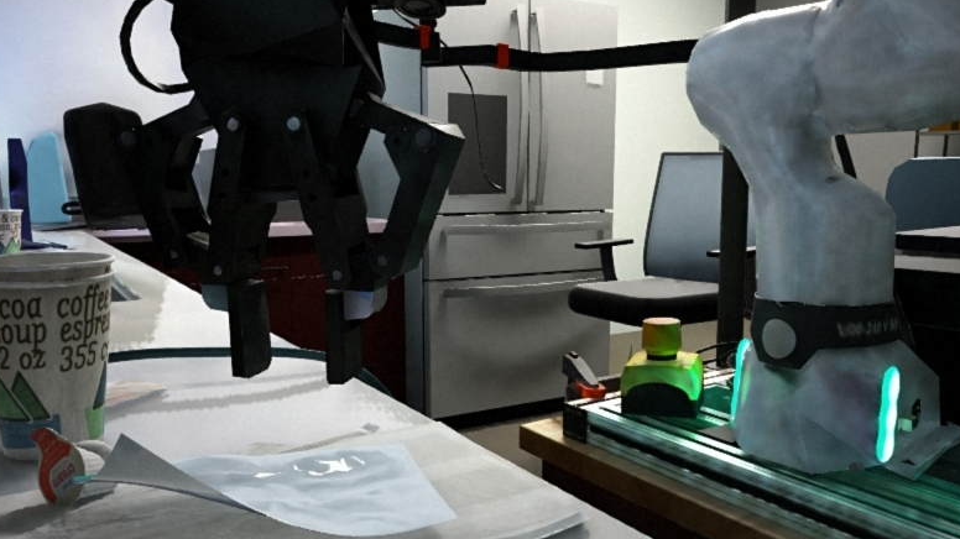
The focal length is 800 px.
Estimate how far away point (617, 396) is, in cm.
91.0
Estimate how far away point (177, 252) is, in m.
0.311
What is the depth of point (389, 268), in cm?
29.2
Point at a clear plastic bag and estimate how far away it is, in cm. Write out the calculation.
Location: (390, 475)
Endpoints: (74, 479), (436, 491)
Apparent span = √((436 − 74)² + (491 − 479)²) = 362 px
True span ≈ 18.7 cm
Distance from the camera = focal length × true span / apparent span = 800 × 18.7 / 362 = 41.3 cm
